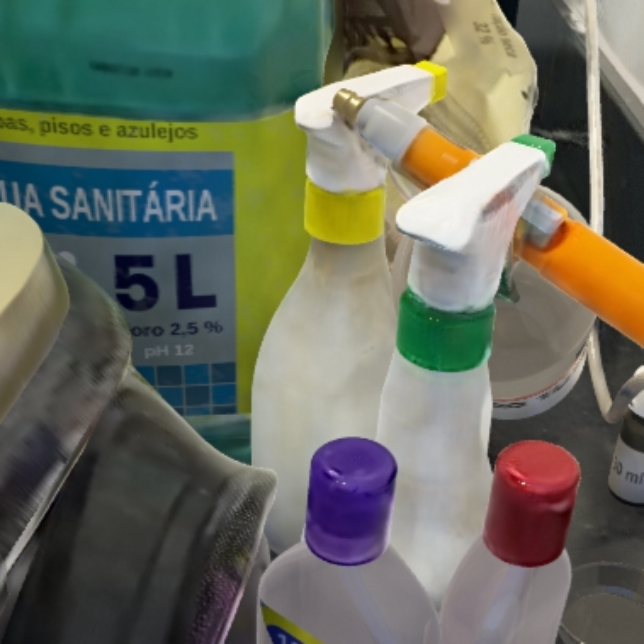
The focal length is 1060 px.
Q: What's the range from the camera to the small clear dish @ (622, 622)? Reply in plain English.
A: Estimated at 46.8 cm.
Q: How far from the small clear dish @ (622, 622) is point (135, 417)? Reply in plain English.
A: Looks like 27.4 cm.
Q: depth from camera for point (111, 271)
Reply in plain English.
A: 46.8 cm or so.
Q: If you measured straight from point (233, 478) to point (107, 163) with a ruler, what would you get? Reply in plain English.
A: I get 16.8 cm.
